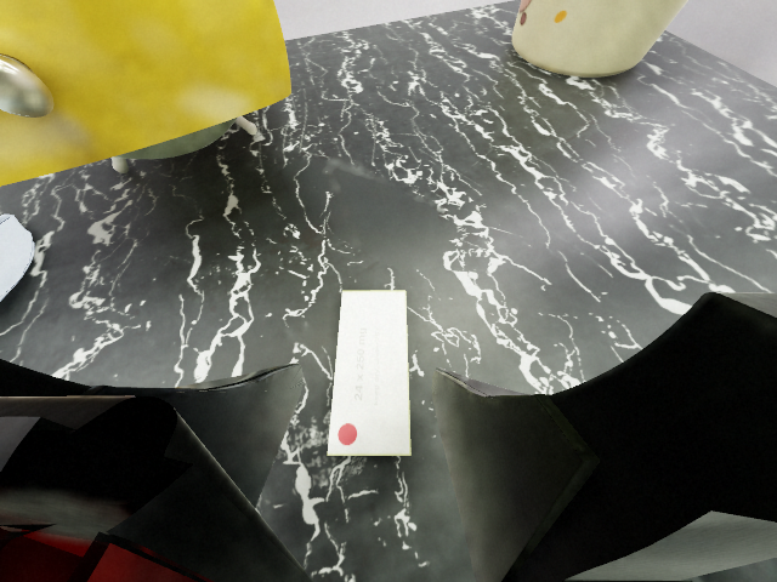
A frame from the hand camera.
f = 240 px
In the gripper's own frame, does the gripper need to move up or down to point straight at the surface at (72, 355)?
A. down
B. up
A
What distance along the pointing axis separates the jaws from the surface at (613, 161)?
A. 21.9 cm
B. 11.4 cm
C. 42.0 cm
A
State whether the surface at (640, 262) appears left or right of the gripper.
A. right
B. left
A
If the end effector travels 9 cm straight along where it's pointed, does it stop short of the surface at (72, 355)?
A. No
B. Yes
A
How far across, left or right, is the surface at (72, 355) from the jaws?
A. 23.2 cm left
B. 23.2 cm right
A
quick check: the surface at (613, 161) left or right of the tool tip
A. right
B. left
A
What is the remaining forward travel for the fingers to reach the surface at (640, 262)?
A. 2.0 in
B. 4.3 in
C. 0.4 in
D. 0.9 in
B
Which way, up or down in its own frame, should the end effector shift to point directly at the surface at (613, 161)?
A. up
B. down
A
